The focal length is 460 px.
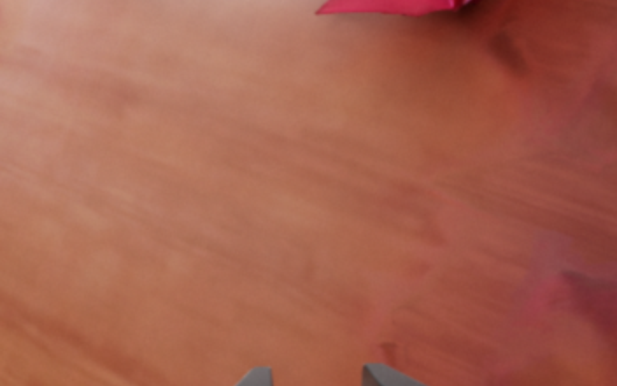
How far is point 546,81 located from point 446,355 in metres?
0.121

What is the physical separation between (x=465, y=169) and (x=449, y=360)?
7.9 cm

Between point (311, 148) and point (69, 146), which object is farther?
point (69, 146)

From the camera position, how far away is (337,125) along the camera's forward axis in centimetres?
21.9

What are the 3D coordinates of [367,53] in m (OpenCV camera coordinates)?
(0.026, -0.064, 0.226)

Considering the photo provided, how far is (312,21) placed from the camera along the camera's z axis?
237mm

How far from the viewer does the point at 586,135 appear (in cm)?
19.9

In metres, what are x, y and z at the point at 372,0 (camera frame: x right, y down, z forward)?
(0.026, -0.080, 0.207)

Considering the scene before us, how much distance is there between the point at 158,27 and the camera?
254mm

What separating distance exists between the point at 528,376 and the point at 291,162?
13.0 cm

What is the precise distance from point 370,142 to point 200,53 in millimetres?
102

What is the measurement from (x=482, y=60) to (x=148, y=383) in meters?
0.208

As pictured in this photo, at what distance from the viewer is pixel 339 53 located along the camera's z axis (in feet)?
0.752

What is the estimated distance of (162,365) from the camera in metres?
0.202

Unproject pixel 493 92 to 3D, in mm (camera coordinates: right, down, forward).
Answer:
(78, -42, 210)

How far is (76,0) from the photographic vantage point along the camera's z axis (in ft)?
0.887

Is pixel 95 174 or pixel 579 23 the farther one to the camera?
pixel 95 174

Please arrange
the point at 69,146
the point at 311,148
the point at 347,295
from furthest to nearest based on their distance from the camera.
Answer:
the point at 69,146, the point at 311,148, the point at 347,295

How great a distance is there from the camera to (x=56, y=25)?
0.880 ft

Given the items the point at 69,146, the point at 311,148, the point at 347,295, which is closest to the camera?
the point at 347,295

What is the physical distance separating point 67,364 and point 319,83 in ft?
0.599

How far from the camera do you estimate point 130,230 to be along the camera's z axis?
0.735ft
